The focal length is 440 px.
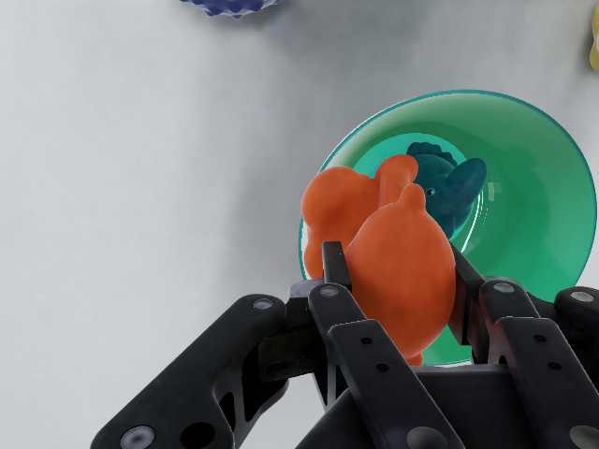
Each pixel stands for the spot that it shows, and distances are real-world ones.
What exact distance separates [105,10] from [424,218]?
0.235 meters

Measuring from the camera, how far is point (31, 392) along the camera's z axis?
36.0 cm

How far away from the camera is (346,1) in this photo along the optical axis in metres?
0.263

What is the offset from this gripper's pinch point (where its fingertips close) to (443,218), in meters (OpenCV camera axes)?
(0.045, -0.018, 0.070)

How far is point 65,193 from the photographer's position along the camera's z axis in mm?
303

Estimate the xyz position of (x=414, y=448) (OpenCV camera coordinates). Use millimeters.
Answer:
(17, 33, 66)

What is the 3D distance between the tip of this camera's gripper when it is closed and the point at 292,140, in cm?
14.6

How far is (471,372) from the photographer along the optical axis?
0.093 m

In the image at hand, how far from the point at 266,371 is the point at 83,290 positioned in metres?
0.261

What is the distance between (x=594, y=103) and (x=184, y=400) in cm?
31.2

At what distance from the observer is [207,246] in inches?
12.49

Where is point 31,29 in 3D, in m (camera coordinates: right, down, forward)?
(-0.161, -0.117, 0.267)

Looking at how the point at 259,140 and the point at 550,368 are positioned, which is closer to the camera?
the point at 550,368

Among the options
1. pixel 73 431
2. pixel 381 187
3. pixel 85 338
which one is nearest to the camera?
pixel 381 187

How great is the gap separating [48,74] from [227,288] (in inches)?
7.18

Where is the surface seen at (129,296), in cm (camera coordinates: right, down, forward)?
(-12.6, 5.4, 33.1)

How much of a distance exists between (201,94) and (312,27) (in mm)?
79

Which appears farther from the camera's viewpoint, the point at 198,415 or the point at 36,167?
the point at 36,167

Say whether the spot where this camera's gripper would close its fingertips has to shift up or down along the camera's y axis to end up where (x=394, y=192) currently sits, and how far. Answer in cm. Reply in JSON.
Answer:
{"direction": "up", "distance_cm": 2.7}

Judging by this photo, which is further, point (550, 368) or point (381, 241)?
point (381, 241)

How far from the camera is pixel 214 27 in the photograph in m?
0.268

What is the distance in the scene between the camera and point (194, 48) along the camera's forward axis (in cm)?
27.2

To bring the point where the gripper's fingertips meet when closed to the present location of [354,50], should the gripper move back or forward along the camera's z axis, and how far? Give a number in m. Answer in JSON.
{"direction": "forward", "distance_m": 0.104}

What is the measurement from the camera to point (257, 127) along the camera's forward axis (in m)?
0.288

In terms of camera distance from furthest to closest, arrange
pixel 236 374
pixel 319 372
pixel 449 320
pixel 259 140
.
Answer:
pixel 259 140, pixel 449 320, pixel 319 372, pixel 236 374

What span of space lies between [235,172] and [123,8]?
0.384 ft

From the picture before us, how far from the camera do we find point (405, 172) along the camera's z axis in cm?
18.6
